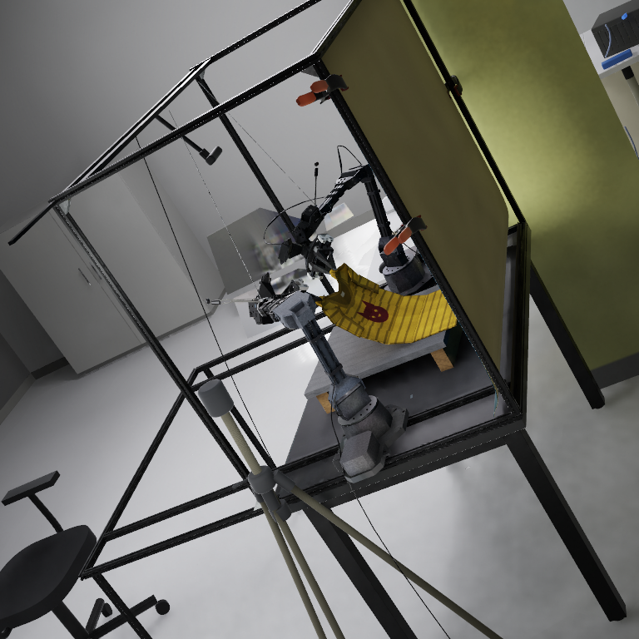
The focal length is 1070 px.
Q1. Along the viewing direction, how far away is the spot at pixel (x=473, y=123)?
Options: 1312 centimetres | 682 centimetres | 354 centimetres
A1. 354 centimetres

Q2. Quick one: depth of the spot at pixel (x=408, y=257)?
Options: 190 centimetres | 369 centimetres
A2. 369 centimetres

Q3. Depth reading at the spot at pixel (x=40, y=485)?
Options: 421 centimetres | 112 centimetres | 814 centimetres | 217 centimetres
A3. 421 centimetres

